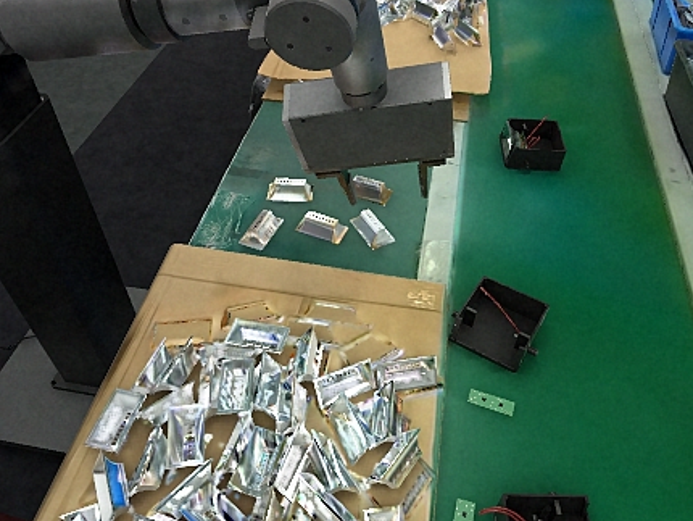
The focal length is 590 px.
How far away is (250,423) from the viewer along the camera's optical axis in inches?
22.11

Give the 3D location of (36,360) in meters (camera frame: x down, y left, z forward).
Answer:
(0.249, 0.773, 1.463)

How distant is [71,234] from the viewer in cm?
110.7

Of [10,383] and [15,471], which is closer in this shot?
[15,471]

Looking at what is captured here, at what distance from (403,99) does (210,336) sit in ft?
1.099

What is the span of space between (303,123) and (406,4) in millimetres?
732

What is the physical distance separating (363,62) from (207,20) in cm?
12.8

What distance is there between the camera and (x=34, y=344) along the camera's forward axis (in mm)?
1497

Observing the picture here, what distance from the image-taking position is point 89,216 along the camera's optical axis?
1158 mm

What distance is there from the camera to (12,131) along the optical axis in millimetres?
927

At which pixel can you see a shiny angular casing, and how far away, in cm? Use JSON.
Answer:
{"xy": [347, 420], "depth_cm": 58.5}

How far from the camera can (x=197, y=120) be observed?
2288 mm

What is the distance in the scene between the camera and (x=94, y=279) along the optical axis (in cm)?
120.5

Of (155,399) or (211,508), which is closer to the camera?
(211,508)

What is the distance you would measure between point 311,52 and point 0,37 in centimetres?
25.9

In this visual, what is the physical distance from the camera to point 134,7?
0.398 meters

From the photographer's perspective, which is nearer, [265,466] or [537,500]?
[537,500]

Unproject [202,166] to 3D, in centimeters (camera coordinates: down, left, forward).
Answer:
(-32.8, 50.8, 208.6)
